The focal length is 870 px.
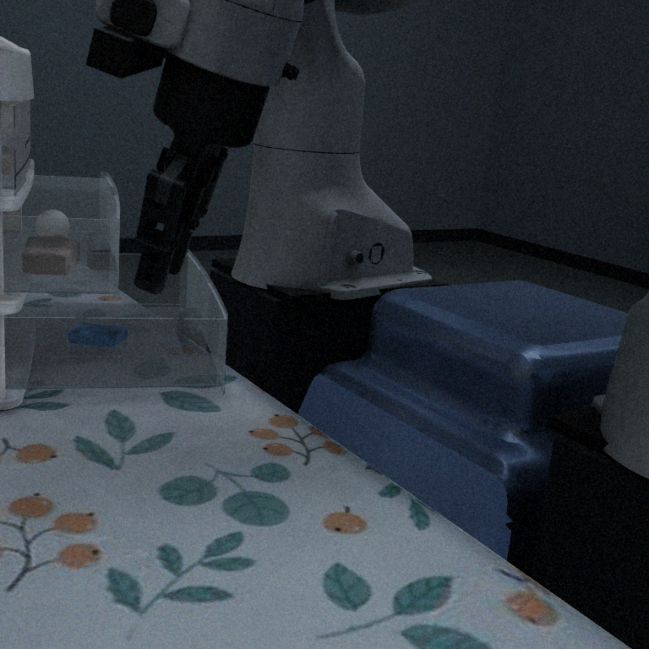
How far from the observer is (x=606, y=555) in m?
0.538

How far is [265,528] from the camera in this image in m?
0.415

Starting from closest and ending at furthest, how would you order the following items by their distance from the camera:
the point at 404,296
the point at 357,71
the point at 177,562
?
the point at 177,562, the point at 404,296, the point at 357,71

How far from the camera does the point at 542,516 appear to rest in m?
0.580

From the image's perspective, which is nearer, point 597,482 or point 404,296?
point 597,482

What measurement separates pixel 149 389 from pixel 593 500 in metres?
0.295

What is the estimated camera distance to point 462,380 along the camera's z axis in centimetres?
70.8

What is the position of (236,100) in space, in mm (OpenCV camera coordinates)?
(-60, -153, 591)

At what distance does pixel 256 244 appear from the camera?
2.915ft

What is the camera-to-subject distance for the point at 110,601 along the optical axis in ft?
1.152

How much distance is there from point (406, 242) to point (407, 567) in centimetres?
59.4

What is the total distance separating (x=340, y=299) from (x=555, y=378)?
27.0 centimetres

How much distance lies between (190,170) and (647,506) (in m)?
0.367

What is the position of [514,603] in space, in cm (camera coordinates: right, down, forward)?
(8.1, 11.9, 36.9)

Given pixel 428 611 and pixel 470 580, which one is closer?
pixel 428 611

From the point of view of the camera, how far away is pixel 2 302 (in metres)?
0.510

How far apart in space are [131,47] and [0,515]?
323 mm

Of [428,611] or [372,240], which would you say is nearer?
[428,611]

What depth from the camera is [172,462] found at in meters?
0.477

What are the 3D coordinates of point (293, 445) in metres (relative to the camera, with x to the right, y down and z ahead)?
(-0.018, 0.071, 0.508)

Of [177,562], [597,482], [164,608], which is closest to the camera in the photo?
[164,608]

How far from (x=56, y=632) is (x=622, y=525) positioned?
0.344 m

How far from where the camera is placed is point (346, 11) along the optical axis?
2.911 feet
